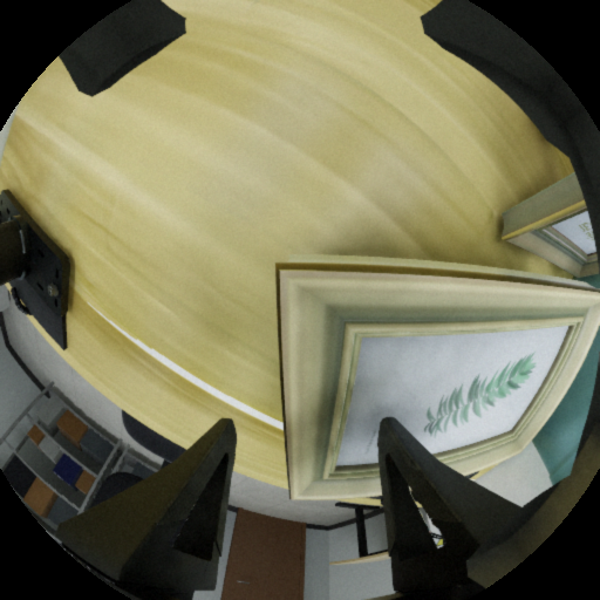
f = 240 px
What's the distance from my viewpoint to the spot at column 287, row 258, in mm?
About 140 mm from the camera.
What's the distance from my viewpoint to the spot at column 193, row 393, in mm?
About 189 mm from the camera.
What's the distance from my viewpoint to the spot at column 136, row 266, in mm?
About 144 mm from the camera.
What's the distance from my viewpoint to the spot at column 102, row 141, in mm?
About 105 mm from the camera.
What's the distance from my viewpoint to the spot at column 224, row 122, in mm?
About 107 mm from the camera.
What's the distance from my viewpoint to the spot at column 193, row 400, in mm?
About 193 mm from the camera.
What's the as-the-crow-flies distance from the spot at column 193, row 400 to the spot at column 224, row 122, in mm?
Roughly 223 mm.
